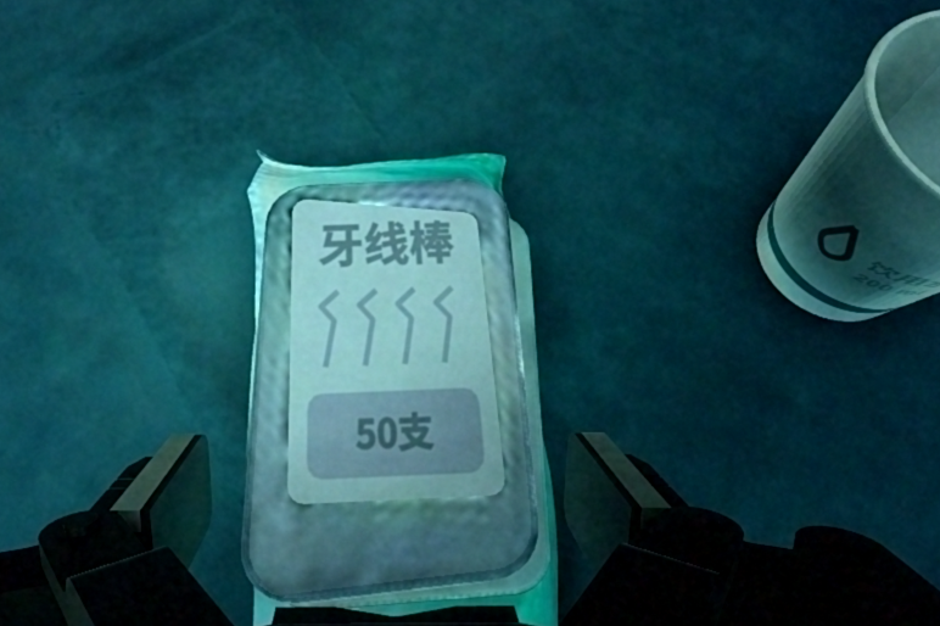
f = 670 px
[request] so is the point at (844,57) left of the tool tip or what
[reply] no
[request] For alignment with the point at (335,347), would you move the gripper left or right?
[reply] left
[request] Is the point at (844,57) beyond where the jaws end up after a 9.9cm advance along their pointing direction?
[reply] yes
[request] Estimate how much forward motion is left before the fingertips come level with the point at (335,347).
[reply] 6mm
